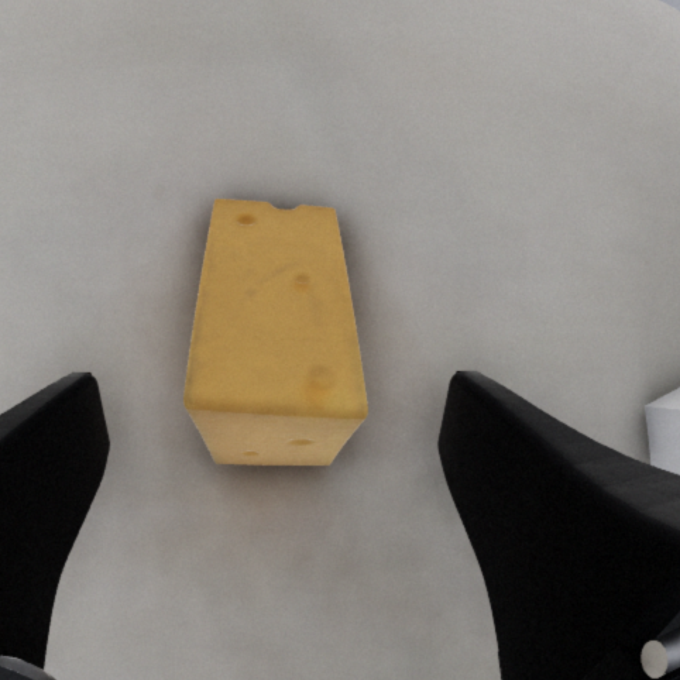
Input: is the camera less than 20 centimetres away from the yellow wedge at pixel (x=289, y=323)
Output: Yep
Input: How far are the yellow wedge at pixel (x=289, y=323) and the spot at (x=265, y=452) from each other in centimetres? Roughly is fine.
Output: 4 centimetres
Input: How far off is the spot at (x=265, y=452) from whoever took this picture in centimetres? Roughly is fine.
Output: 11 centimetres
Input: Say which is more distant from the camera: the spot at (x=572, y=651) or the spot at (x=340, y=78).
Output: The spot at (x=340, y=78)
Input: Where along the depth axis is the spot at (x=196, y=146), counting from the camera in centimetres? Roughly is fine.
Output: 13 centimetres
